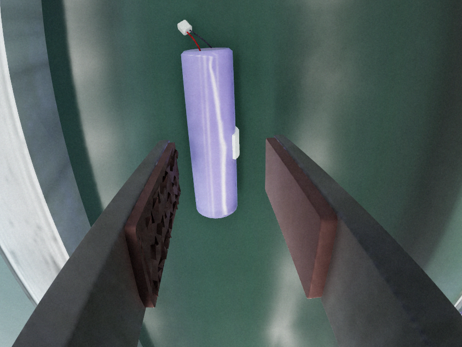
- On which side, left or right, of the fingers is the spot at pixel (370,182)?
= right
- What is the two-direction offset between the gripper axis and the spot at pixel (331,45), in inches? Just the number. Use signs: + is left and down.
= [-1.9, -1.8]
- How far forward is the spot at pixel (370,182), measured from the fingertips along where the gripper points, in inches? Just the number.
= 1.6
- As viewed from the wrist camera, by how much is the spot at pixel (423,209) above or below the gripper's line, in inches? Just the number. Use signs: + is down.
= +2.0
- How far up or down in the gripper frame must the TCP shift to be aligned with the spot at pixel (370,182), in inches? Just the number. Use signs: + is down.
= +0.9
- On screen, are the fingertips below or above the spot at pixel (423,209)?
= above
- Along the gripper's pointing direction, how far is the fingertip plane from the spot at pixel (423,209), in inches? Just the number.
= 2.1
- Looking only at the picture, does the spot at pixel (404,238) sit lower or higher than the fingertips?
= lower
